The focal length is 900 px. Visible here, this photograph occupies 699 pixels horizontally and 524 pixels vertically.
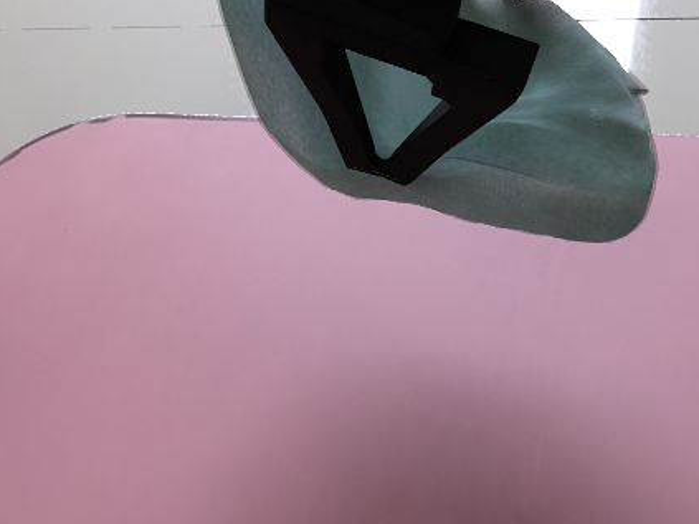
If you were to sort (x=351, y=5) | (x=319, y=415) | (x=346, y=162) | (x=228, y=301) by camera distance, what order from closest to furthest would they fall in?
(x=351, y=5), (x=346, y=162), (x=319, y=415), (x=228, y=301)

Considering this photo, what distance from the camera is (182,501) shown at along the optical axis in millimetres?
289

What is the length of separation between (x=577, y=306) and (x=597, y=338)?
0.050 feet

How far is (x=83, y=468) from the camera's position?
302mm

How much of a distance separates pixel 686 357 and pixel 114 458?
0.20 metres

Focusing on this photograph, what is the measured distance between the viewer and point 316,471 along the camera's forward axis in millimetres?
290

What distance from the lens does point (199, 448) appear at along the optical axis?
30.2cm

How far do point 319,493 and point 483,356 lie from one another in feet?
0.24

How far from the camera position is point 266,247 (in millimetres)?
362

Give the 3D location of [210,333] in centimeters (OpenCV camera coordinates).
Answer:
(-5.2, 2.6, 33.5)

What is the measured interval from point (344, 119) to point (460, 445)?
112mm

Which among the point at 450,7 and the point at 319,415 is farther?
the point at 319,415

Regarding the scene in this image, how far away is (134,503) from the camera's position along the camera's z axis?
29.1 cm

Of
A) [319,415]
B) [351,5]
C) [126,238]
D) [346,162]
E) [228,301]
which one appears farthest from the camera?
[126,238]

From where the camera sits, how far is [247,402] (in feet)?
1.02

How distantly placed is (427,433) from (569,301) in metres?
0.07

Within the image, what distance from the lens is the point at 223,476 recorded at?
29.3 cm

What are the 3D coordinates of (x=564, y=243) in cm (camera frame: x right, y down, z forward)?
(8.3, -0.7, 34.3)

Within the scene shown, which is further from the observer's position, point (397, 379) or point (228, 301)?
point (228, 301)

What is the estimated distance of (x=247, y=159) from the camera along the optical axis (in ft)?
1.32

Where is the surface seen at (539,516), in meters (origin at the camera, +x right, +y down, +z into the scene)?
(0.057, 0.076, 0.270)

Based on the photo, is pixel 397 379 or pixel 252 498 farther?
pixel 397 379

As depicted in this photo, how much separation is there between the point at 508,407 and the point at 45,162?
0.25 m
